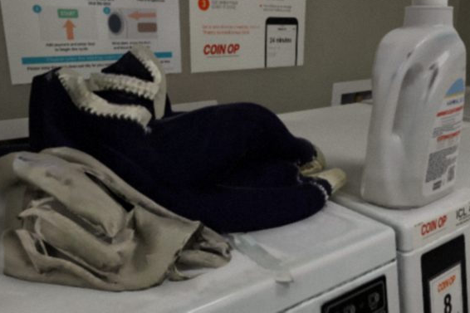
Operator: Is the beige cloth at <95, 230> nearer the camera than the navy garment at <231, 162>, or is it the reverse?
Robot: the beige cloth
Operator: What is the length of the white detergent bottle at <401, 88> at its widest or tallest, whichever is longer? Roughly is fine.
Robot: 27 centimeters
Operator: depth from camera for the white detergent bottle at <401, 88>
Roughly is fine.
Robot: 61 centimeters
